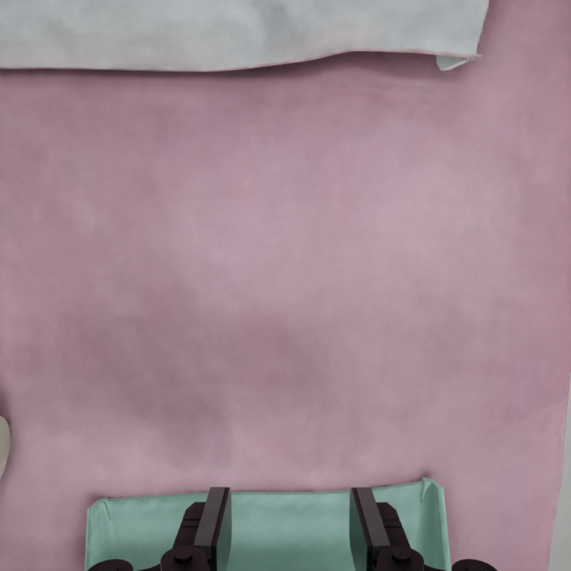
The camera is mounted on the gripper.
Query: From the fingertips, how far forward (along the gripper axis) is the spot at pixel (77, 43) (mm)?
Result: approx. 26 millimetres
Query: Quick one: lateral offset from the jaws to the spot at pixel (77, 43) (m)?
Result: left by 0.073 metres
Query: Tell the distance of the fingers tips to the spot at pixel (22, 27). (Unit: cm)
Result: approx. 19.0 centimetres
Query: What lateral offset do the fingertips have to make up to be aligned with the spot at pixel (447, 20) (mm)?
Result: right by 51 millimetres
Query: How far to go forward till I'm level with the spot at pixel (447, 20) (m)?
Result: approx. 0.018 metres
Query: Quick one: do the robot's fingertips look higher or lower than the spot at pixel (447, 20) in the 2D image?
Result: lower
